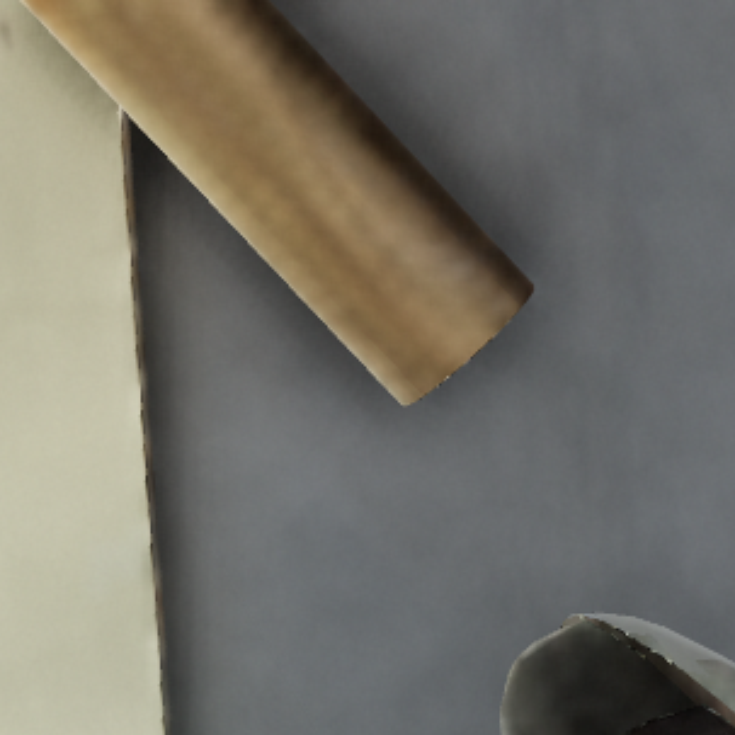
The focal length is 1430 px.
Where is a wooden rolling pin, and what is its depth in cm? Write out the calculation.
Location: (420, 251)
Edges: (216, 208), (347, 85)
Size in pixels = √((347 − 216)² + (208 − 85)²) = 180 px
True size ≈ 2.5 cm
Depth = focal length × true size ÷ size in pixels = 1430 × 2.5 ÷ 180 = 19.9 cm
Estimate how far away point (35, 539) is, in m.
0.245
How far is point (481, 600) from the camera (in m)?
0.244
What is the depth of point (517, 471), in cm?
23.9
